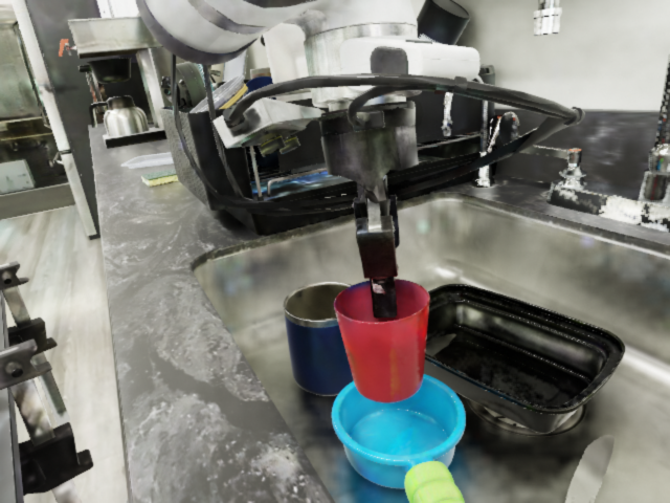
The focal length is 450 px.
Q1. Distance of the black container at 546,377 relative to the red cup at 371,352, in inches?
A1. 10.0in

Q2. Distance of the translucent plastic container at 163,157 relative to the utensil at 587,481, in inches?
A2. 49.7in

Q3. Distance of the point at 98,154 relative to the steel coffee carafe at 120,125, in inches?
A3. 9.1in

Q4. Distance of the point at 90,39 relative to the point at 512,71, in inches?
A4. 61.4in

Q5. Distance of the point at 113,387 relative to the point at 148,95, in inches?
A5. 46.6in

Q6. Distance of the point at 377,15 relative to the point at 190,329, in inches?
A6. 11.0in

